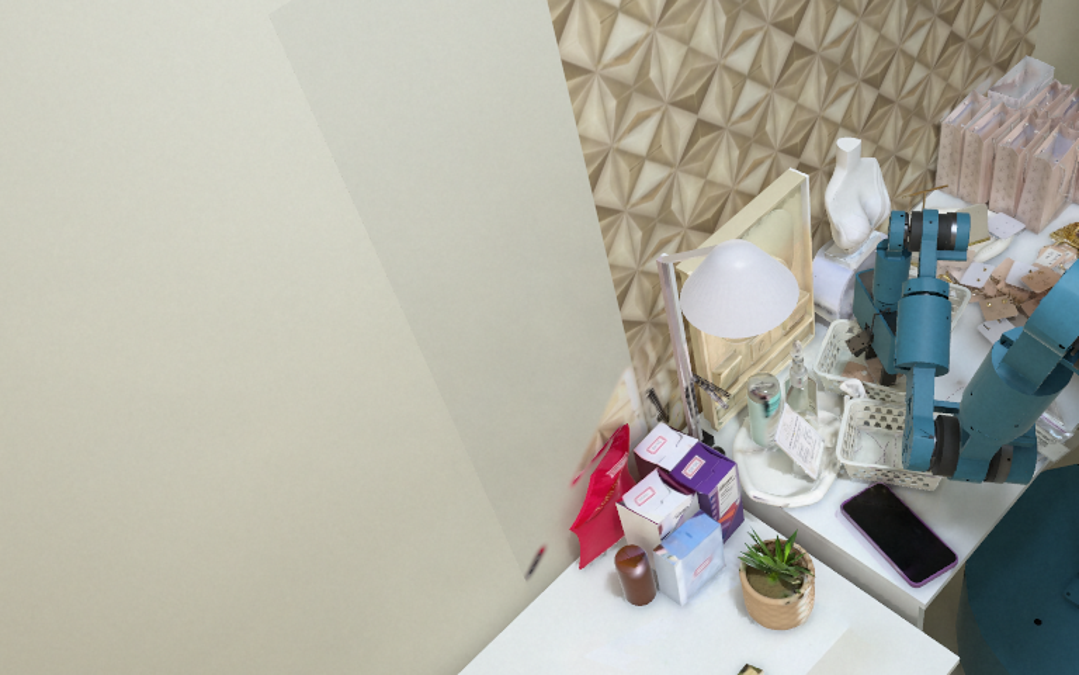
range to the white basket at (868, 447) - 156 cm
